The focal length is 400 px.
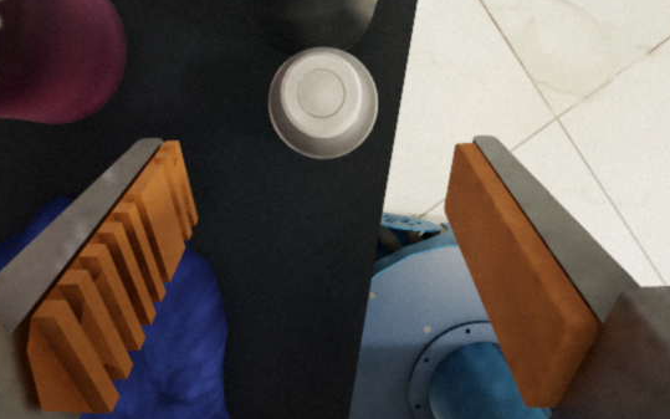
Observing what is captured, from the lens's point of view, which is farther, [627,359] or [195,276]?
[195,276]

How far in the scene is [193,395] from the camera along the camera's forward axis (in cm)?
18.2

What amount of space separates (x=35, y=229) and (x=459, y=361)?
2.080 feet

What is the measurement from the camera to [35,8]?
123mm

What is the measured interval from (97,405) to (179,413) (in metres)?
0.161

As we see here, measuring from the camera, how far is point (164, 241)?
60 millimetres

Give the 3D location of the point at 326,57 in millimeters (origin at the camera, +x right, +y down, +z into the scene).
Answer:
(-2, -39, 102)

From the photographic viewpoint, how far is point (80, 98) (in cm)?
16.1

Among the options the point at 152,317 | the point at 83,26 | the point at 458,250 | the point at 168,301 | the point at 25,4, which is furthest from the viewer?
the point at 458,250

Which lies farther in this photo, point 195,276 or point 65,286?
point 195,276

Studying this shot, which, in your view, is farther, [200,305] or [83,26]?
[200,305]

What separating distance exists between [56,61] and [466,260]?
149 mm

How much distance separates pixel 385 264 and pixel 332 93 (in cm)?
61.6

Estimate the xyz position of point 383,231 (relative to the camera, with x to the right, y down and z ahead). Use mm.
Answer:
(92, 42, 750)

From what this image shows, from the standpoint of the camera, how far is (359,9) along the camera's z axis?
0.434ft

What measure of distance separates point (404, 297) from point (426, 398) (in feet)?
0.604

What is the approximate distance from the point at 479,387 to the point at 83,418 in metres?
0.547

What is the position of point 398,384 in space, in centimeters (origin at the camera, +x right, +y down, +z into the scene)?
(11.3, 30.9, 70.9)

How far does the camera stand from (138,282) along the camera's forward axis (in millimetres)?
52

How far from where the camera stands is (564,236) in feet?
0.149

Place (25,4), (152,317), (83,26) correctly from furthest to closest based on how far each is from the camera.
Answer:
(83,26), (25,4), (152,317)

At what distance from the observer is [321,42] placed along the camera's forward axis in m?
0.150

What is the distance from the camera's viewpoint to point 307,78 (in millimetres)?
104
